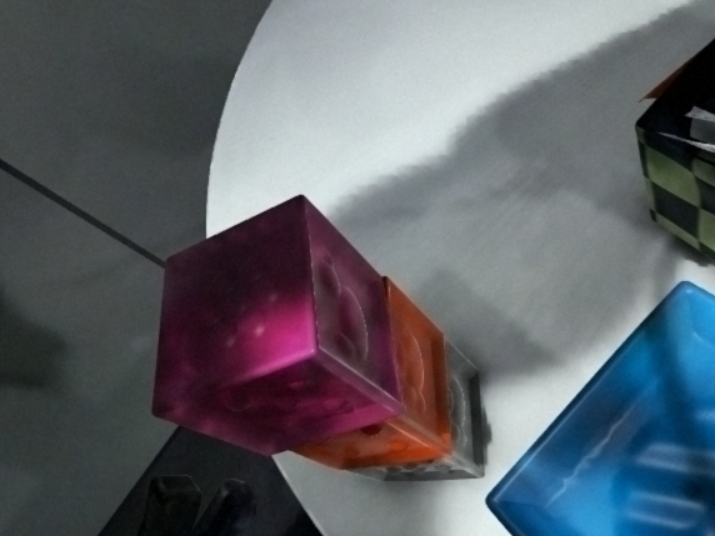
- the depth at the magenta block near column 284, row 342?
- 5.5 in.
- What's the camera's distance to point column 175, row 131?
- 41.8 in.
- Am I right that point column 40, row 178 is closer to the camera than point column 196, row 287, or not? Reply YES or NO.
- NO.
- How far into the scene is point column 291, row 248, counting from the camera?
- 6.1 in.
- Out of point column 586, row 506 and point column 146, row 145, which is closer in?
- Point column 586, row 506.
- From the camera, how far is point column 131, row 520?
- 50.5 in.
- what is distance between point column 291, row 248 and point column 175, row 131
- 39.4 in.
